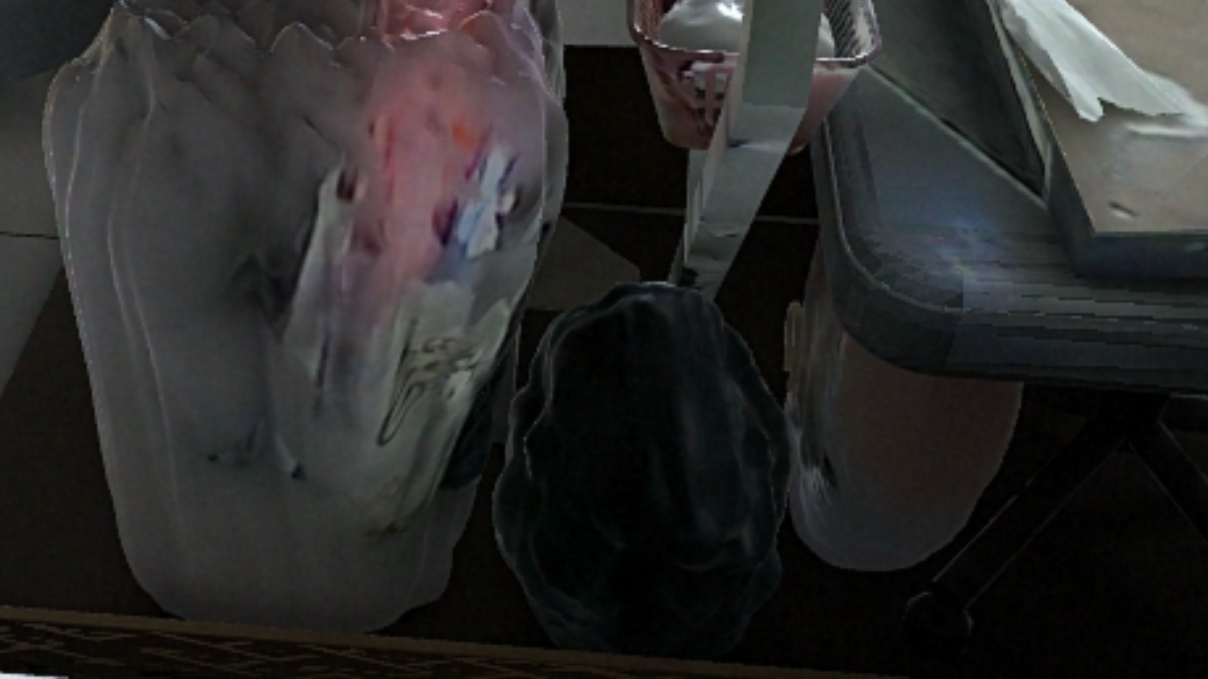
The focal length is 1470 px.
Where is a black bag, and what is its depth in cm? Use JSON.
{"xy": [672, 522], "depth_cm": 88.9}
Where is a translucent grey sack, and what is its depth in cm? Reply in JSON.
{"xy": [275, 222], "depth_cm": 76.8}
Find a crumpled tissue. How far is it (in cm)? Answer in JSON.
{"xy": [1025, 1], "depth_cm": 90.0}
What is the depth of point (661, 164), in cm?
137.0
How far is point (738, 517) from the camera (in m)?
0.89
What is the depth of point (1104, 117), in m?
0.86
